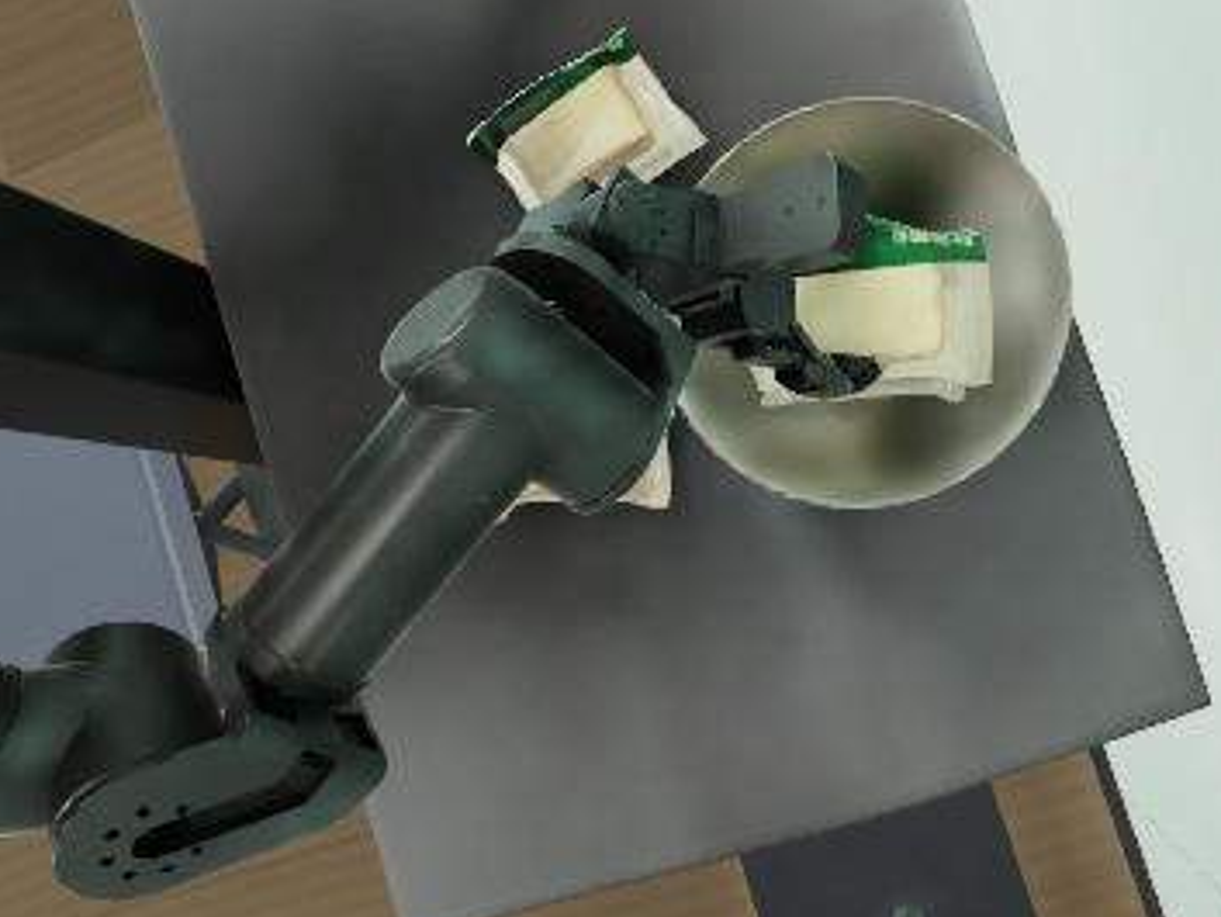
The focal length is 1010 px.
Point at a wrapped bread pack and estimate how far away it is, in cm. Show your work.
Location: (541, 136)
Edges: (501, 175), (656, 82)
Size in the image = √((656 - 501)² + (175 - 82)²) = 181 px
True size ≈ 14.8 cm
Depth = focal length · true size / size in the image = 1010 · 14.8 / 181 = 82.6 cm
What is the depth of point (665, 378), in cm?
53.1
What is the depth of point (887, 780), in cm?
82.0
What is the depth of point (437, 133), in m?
0.90
